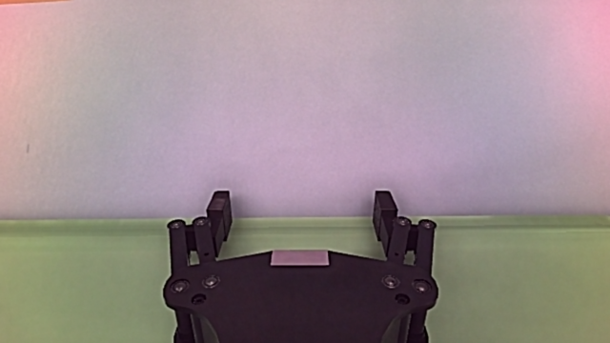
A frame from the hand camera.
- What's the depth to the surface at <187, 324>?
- around 13.4 cm
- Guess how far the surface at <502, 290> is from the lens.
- around 18.6 cm
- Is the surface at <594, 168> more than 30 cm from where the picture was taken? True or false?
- false
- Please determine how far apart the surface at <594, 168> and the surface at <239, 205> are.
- around 18.9 cm
